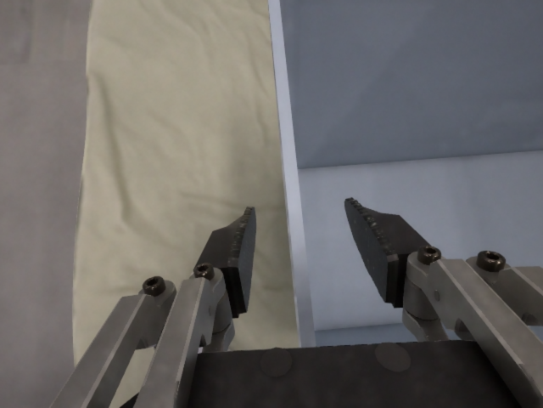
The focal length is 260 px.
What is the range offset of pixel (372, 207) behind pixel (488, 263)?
385 mm
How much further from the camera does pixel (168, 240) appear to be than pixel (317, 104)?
154 mm
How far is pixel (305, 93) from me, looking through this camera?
267 mm
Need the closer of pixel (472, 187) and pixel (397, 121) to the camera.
Pixel (397, 121)
